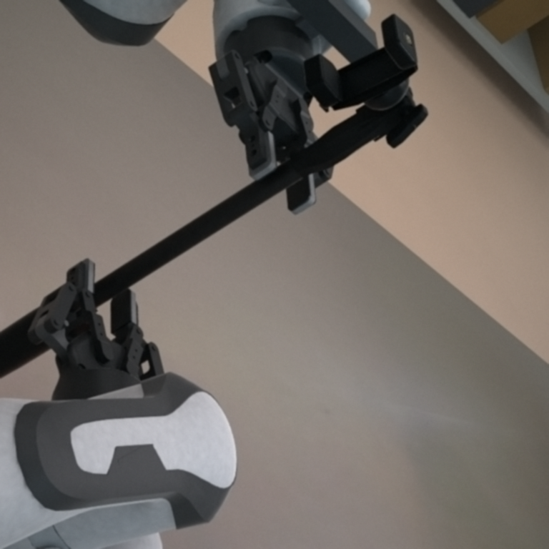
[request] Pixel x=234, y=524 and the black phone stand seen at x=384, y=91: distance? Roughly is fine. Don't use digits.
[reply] one hundred forty-three centimetres
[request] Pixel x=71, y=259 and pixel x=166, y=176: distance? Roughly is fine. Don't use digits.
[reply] forty-three centimetres
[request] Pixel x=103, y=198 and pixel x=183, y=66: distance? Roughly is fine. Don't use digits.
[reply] fifty-seven centimetres
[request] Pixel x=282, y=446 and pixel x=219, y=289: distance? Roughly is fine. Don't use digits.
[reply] twenty-nine centimetres
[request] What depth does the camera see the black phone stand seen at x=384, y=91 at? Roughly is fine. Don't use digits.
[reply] one hundred twenty-two centimetres
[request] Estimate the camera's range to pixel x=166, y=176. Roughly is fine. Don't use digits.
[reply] two hundred ninety-three centimetres
